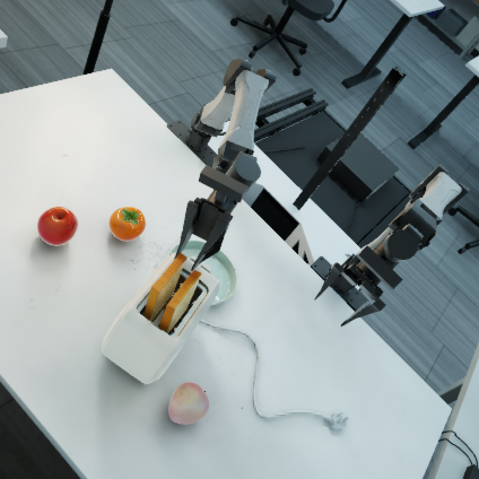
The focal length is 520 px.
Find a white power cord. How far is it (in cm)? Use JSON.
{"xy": [340, 421], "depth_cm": 116.3}
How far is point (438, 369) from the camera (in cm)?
257.7
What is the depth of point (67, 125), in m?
1.364
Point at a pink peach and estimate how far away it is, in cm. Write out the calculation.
Position in the image: (185, 402)
Endpoints: (188, 381), (188, 423)
Span in the image = 423 − 381 = 42 px
True span ≈ 7.6 cm
Depth = focal length × true span ÷ span in the image = 520 × 7.6 ÷ 42 = 94.1 cm
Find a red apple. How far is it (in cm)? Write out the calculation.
Position in the image: (49, 225)
Endpoints: (43, 239), (71, 211)
Span in the image = √((71 − 43)² + (239 − 211)²) = 40 px
True span ≈ 8.3 cm
Depth = focal length × true span ÷ span in the image = 520 × 8.3 ÷ 40 = 107.9 cm
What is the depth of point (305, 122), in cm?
201.4
